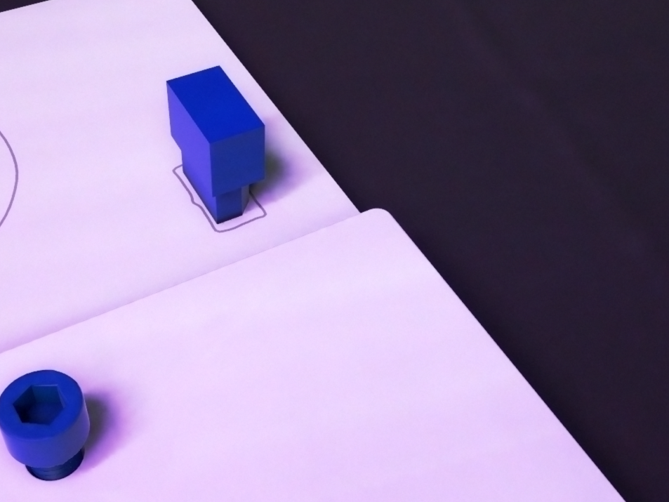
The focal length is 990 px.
Question: Please compare the point at (x=462, y=320) and the small blue cylinder at pixel (x=54, y=409) and say which is nearer to the camera.
Answer: The small blue cylinder at pixel (x=54, y=409).

Question: Please compare the point at (x=24, y=399) and the point at (x=538, y=89) and say which is nearer to the camera.
Answer: The point at (x=24, y=399).

Question: Please compare the point at (x=658, y=222) and the point at (x=2, y=5) and say which is nearer to the camera.
Answer: The point at (x=658, y=222).

Question: Is the point at (x=526, y=115) less than 0.5 m out from the lens?
Answer: Yes.

